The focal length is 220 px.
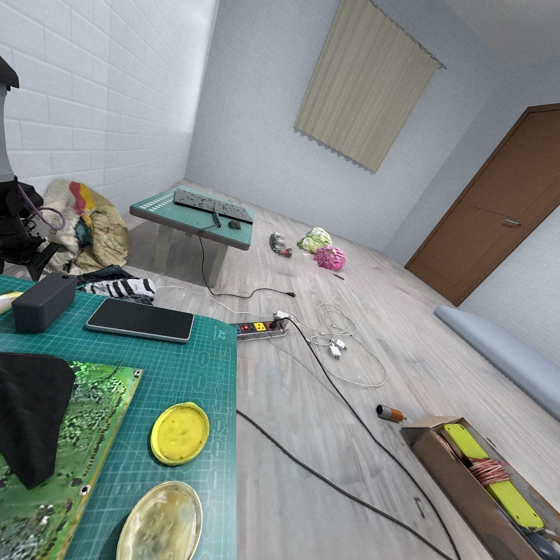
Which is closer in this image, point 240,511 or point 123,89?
point 240,511

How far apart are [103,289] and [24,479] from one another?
55.2cm

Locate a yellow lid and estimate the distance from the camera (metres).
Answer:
(171, 426), 0.296 metres

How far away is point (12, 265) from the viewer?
70.3 cm

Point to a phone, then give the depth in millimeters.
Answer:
(115, 314), 389 millimeters

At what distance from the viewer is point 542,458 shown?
2.927 ft

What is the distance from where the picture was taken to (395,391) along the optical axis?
896 mm

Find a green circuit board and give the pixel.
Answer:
(83, 451)

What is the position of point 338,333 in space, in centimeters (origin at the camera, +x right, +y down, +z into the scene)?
(28.5, 26.1, 107.2)

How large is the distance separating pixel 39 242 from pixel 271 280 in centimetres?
93.3

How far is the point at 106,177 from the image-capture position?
39.93 inches

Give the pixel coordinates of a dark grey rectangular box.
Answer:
[44,298]

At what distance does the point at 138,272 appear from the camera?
90.6cm

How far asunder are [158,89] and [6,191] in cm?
123.1

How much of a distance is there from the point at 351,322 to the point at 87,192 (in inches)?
54.94

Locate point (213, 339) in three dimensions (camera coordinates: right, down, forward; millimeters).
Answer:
(-138, 122, 451)

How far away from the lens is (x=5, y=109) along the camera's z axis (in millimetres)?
548

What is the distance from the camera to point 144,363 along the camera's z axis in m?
0.353

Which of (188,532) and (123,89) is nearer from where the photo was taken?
(188,532)

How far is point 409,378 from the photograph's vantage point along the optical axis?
100.4 cm

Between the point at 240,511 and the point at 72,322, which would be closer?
the point at 72,322
